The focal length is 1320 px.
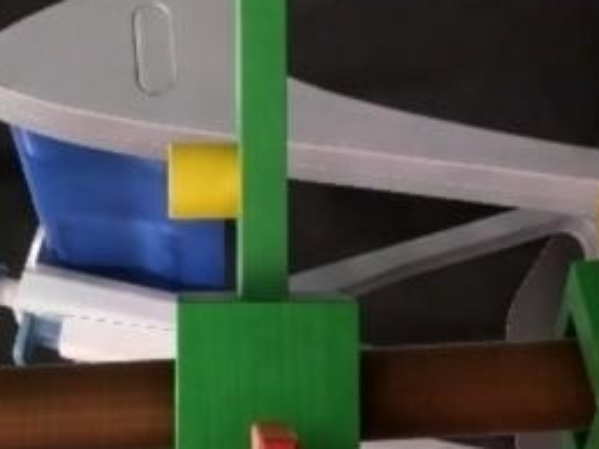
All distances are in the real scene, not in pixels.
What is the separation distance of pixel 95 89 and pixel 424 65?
0.610 m

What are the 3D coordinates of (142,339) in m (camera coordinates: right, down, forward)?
(-0.057, 0.041, 0.473)

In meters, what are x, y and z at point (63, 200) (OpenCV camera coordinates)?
(-0.079, -0.008, 0.439)

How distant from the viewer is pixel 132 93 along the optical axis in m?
0.370

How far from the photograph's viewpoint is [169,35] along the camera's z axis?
37.9cm

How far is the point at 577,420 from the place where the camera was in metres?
0.229

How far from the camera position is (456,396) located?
225 mm

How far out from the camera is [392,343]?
92.2cm

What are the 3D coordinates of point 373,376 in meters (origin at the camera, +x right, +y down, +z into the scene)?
(0.012, 0.025, 0.225)

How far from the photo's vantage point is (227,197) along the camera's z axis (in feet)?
0.734

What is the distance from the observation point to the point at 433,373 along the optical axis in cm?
22.6

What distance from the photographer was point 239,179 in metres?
0.223

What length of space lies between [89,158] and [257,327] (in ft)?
0.681

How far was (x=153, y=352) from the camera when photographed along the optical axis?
18.62 inches

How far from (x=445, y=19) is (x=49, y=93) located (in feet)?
2.119
